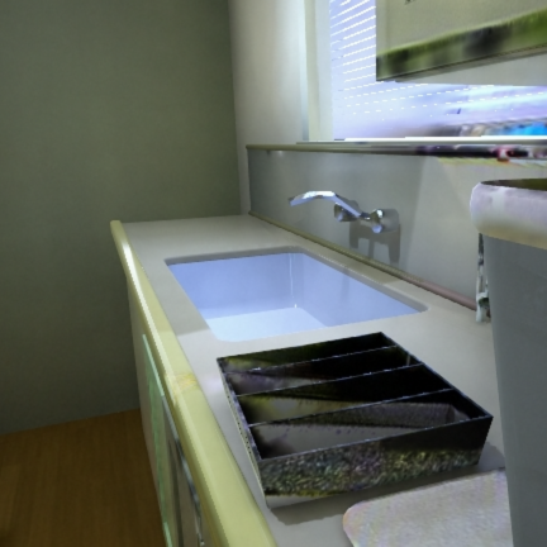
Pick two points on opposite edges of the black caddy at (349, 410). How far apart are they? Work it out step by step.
Real size ≈ 21.8 cm
Edges: (239, 434), (457, 388)
Size in pixels = √((457 - 239)² + (434 - 388)²) = 223 px
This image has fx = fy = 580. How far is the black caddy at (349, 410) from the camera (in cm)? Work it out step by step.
Depth = focal length · real size / size in pixels = 580 · 21.8 / 223 = 56.7 cm
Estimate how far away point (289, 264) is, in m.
1.703
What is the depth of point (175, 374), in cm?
73.7
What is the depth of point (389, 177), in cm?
128.4
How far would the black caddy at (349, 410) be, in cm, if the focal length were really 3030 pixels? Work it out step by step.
Depth = focal length · real size / size in pixels = 3030 · 21.8 / 223 = 296.2 cm
